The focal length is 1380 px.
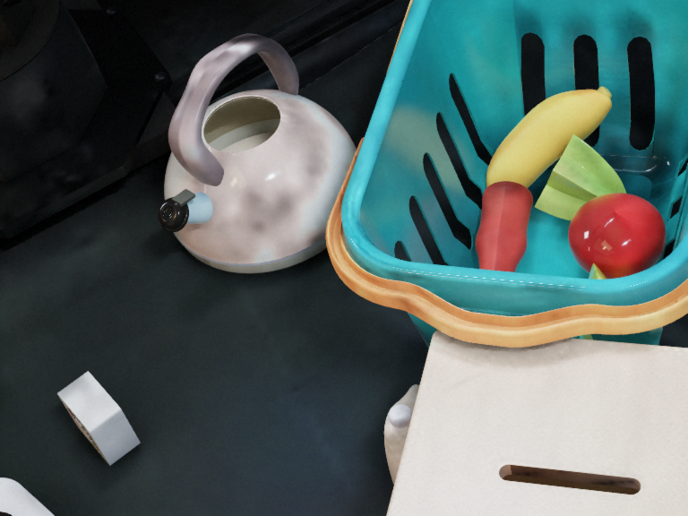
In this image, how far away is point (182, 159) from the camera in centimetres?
79.4

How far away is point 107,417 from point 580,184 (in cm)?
29.4

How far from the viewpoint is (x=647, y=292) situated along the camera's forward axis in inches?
24.41

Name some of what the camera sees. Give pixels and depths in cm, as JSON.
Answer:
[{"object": "small white block", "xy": [112, 433], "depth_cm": 75.7}]

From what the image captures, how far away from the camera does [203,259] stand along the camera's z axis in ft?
2.775

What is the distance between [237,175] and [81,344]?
14.1 centimetres

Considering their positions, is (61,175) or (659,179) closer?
(659,179)

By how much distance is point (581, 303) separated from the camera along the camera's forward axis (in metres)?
0.626

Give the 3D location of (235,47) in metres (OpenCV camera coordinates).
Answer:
(-0.063, -0.121, 0.795)

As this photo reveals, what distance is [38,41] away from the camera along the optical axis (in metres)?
0.854

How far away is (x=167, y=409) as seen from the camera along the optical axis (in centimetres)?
79.0

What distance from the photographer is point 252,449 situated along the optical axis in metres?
0.761

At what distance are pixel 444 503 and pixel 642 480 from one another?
0.084 m

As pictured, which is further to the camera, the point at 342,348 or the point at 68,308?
the point at 68,308

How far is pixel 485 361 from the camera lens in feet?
2.077

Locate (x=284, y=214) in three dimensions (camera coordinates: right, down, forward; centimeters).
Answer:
(-3.5, -2.6, 81.4)

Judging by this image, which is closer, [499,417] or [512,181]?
[499,417]

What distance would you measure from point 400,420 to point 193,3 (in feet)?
1.537
